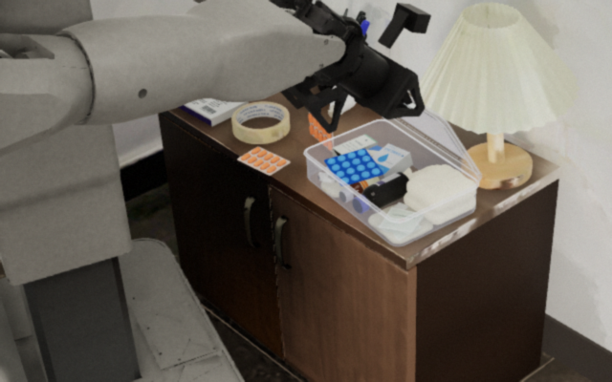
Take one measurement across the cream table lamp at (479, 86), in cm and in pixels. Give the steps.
Real span ≈ 18.2 cm
Edge pixels: (433, 58), (543, 126)
Span in the image = √((543 - 433)² + (126 - 58)²) = 129 px
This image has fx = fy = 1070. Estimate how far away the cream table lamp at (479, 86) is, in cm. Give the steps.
Depth = focal length · real span / span in the image = 1070 · 18.2 / 129 = 151.0 cm
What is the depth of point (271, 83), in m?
1.178
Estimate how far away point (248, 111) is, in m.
1.741
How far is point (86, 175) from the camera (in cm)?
124.8
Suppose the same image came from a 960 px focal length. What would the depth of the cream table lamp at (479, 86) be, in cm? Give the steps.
Depth = focal length · real span / span in the image = 960 · 18.2 / 129 = 135.4 cm
